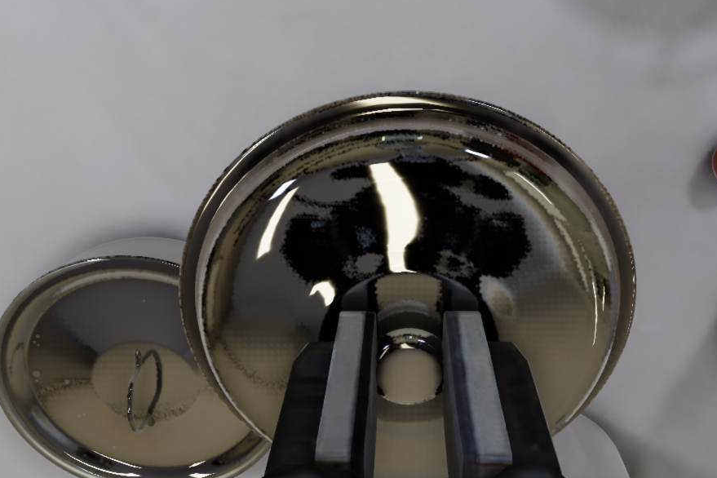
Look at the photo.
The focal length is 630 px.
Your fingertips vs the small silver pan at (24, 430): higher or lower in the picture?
The fingertips are higher in the picture.
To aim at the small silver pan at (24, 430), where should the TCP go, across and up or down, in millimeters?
Shift it 132 mm to the left and 88 mm down.
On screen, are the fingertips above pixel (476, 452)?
Yes.
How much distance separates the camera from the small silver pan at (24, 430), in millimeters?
Estimated at 218 mm.
